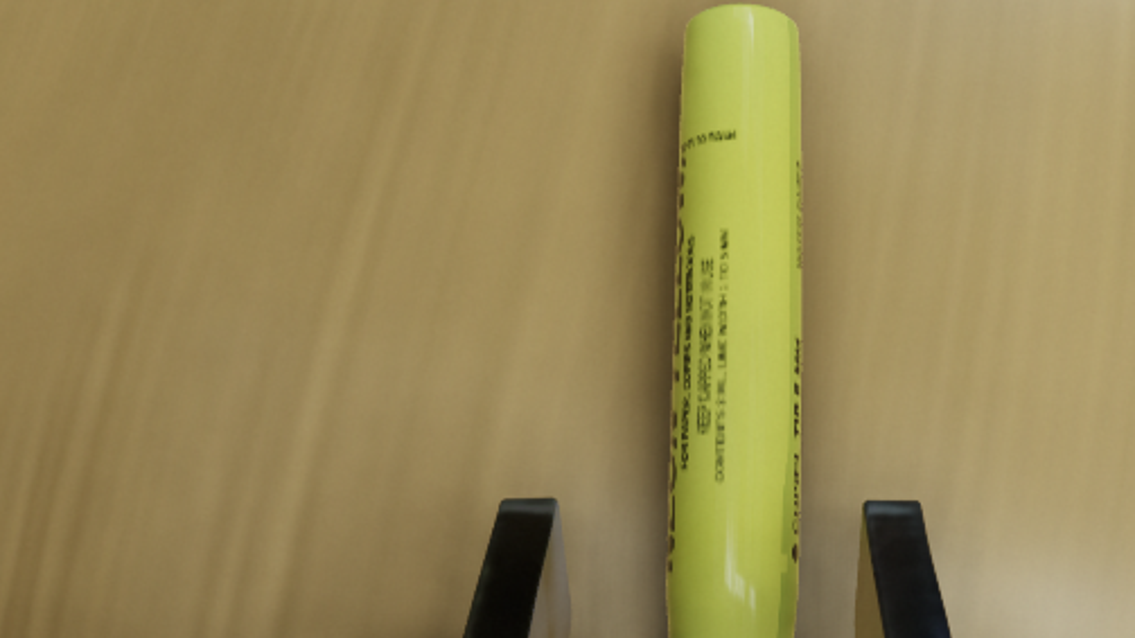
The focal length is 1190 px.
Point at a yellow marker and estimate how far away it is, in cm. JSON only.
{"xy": [732, 521], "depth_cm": 14.8}
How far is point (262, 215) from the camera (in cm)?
18.1
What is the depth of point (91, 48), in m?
0.191
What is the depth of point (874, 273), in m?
0.176
